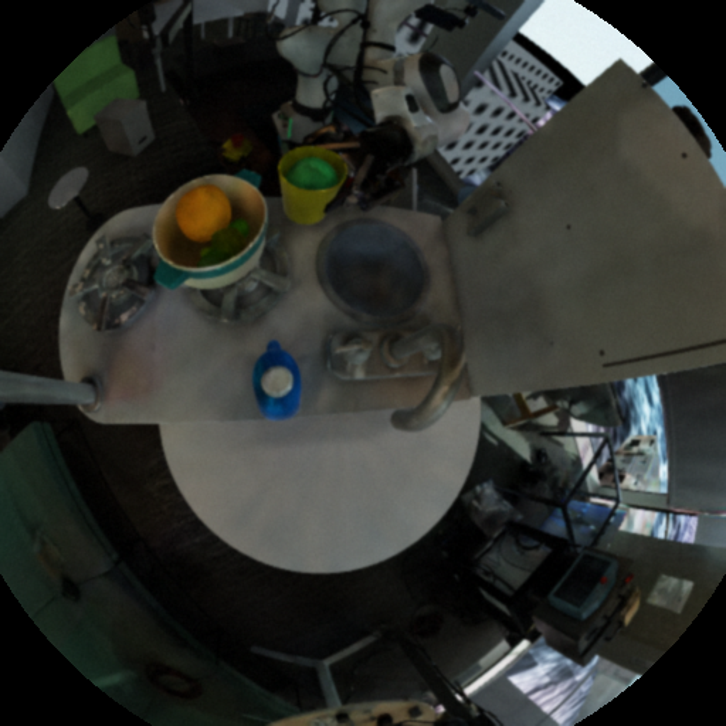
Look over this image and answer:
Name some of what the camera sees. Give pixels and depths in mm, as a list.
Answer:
- trolley (485,560): 1340 mm
- sink basin (382,272): 444 mm
- yellow cup (297,210): 302 mm

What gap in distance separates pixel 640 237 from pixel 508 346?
20.1 centimetres

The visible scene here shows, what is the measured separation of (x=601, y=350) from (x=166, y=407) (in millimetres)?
449

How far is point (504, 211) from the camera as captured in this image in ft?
0.95

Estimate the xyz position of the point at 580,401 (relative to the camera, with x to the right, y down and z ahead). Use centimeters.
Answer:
(105.5, 18.9, 111.6)

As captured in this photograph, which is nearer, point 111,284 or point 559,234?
point 559,234

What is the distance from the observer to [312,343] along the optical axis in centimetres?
33.7

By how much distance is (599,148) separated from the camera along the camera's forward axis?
0.15 m

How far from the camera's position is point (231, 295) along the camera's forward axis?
0.29m

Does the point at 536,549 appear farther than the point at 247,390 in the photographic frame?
Yes

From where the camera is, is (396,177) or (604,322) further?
(396,177)

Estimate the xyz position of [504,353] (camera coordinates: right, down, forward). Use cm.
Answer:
(17.3, -1.1, 32.5)

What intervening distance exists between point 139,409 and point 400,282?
1.321ft

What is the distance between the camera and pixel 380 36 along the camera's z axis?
0.26 meters

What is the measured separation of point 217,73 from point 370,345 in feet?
4.26

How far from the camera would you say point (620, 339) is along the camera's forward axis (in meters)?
0.18

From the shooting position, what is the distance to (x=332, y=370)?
0.33 m

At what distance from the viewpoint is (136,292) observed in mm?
255
